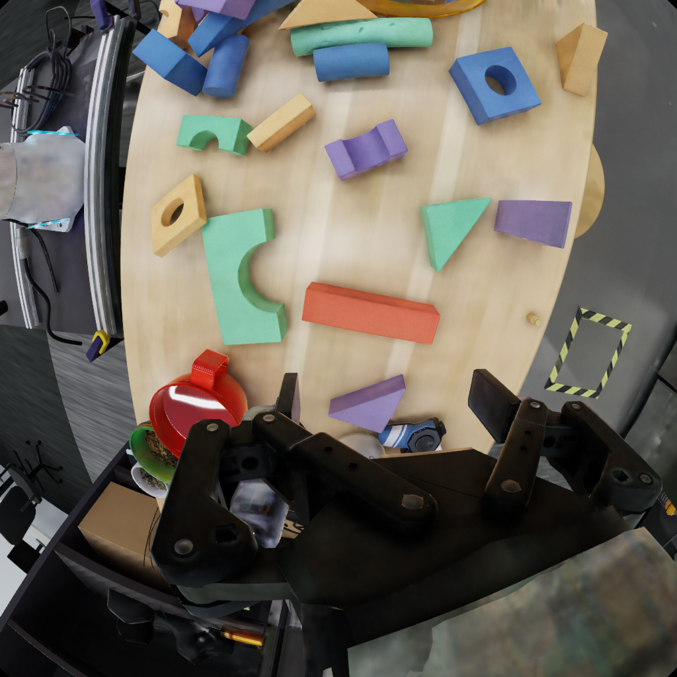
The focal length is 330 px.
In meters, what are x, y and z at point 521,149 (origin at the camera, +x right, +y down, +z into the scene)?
(0.216, -0.223, 0.295)

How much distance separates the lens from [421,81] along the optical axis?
278 mm

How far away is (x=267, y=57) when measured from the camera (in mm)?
275

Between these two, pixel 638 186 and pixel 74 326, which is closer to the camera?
pixel 74 326

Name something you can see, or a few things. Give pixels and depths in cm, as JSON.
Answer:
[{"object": "small blue block", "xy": [217, 84], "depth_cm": 25.9}, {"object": "purple triangle block", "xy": [366, 401], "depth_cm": 39.4}, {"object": "long red block", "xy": [348, 303], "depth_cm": 34.6}, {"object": "yellow square block", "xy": [191, 224], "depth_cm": 30.6}, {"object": "small green arch block", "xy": [196, 134], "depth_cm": 28.4}, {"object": "large green arch block", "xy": [240, 236], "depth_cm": 32.6}]

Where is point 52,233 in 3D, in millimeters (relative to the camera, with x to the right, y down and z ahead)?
(-521, -192, 409)

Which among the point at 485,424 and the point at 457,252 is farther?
the point at 457,252

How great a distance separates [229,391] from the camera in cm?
39.0

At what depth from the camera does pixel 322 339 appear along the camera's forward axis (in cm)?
40.6

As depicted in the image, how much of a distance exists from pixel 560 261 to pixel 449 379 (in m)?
0.217

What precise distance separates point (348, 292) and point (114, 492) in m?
1.272

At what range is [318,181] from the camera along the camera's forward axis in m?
0.334

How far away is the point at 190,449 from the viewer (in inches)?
3.35

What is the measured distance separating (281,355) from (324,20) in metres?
0.403

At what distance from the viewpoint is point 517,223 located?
27.6 centimetres

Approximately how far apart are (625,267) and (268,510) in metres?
1.932

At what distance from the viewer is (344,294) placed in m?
0.349

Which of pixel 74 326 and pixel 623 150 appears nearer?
pixel 74 326
